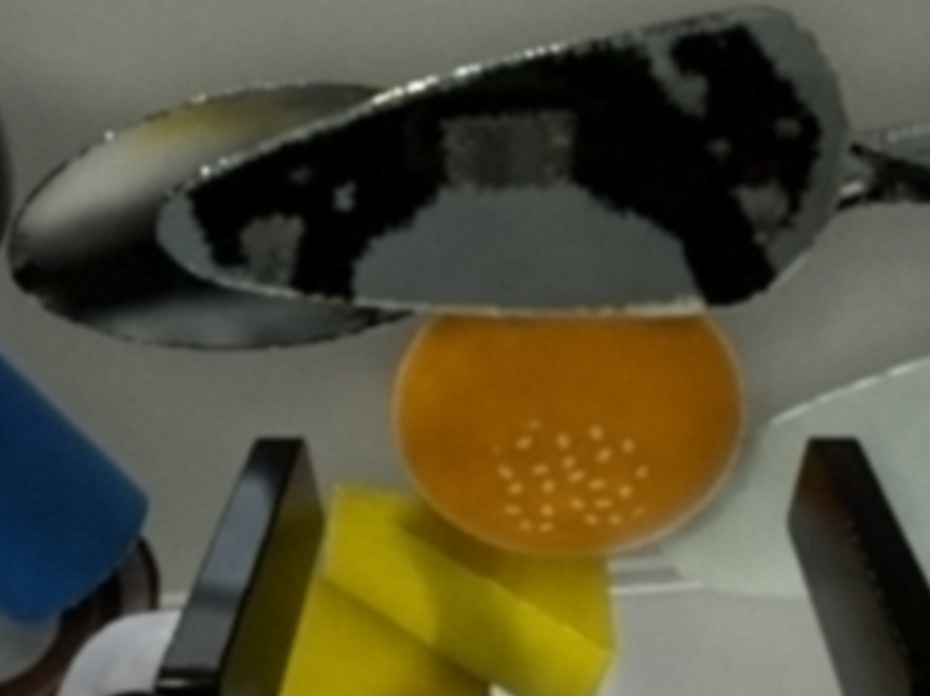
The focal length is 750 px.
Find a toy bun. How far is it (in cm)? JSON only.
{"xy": [499, 394], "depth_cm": 11.7}
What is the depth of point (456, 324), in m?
0.120
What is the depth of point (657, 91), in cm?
9.2
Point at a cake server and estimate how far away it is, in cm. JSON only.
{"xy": [517, 214], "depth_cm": 10.2}
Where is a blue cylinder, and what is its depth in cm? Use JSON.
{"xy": [42, 537], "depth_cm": 12.3}
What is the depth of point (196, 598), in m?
0.089
